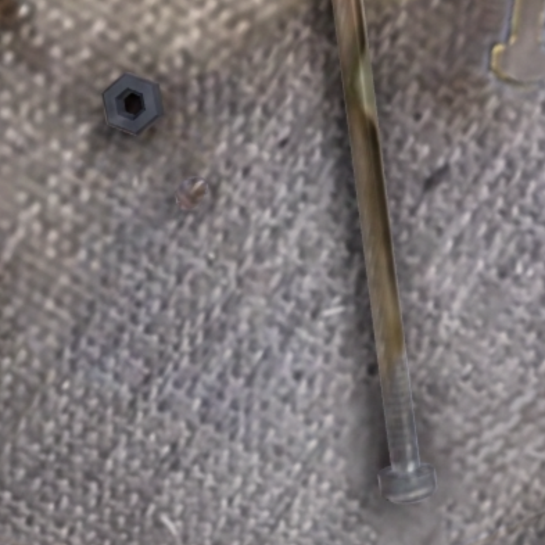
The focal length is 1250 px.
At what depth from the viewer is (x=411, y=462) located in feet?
0.504

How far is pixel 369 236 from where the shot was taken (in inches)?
5.93

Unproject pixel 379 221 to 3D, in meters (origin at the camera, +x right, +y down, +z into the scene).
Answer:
(0.013, -0.006, 0.150)

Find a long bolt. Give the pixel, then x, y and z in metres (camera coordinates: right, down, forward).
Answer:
(347, 9), at (0.009, -0.030, 0.147)

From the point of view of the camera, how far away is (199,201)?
153mm

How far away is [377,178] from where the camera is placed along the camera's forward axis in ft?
0.491

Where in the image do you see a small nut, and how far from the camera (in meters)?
[143, 119], 0.151 meters

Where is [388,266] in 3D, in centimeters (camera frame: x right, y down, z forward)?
(1.4, -0.1, 15.1)

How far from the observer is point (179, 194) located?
153 mm

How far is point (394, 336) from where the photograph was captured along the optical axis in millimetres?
152

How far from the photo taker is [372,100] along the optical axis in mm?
149

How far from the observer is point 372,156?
0.149 meters
